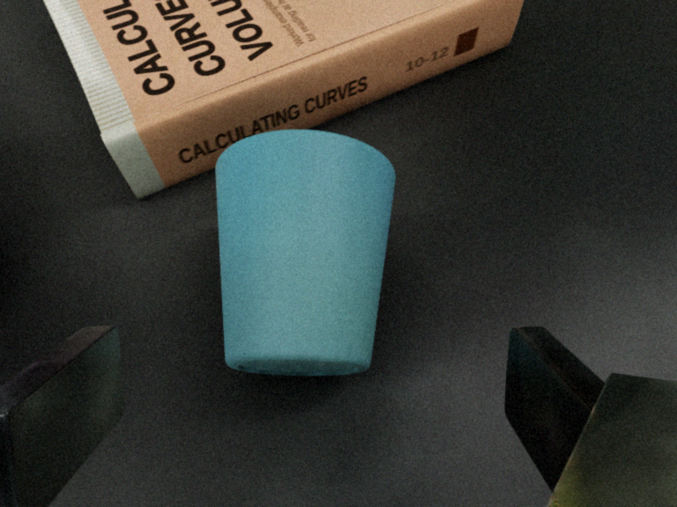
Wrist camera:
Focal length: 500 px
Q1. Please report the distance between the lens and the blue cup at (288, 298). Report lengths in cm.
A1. 17.0 centimeters

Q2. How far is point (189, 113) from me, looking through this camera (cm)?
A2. 23.2 centimeters

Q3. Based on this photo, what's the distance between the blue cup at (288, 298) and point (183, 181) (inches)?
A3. 5.0 inches

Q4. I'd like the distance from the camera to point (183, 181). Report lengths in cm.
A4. 26.5 centimeters

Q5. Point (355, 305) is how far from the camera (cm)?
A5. 17.8 centimeters

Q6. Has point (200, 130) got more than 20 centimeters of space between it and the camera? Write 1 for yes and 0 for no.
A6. 1

